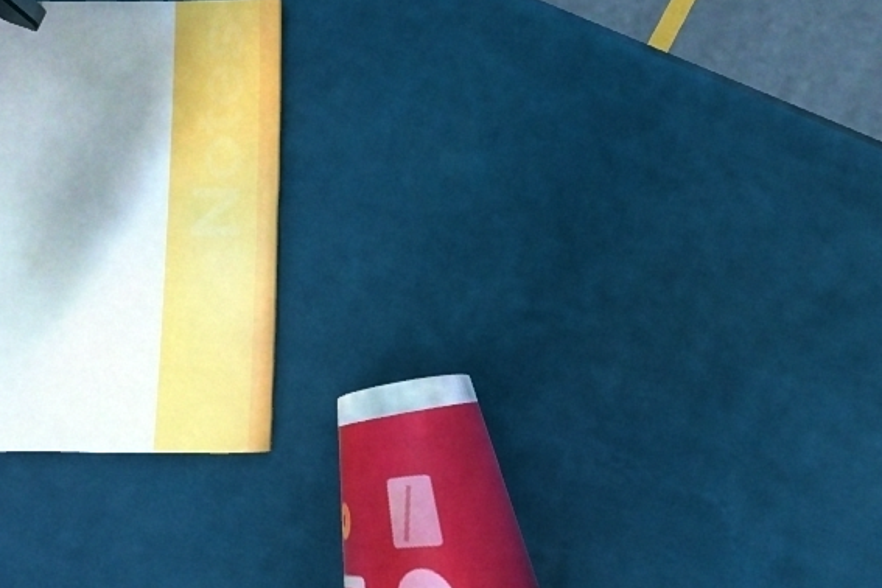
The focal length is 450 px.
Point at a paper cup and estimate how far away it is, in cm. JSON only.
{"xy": [447, 574], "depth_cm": 13.4}
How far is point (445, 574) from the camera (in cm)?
13.4
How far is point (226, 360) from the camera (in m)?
0.201
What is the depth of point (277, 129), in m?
0.207
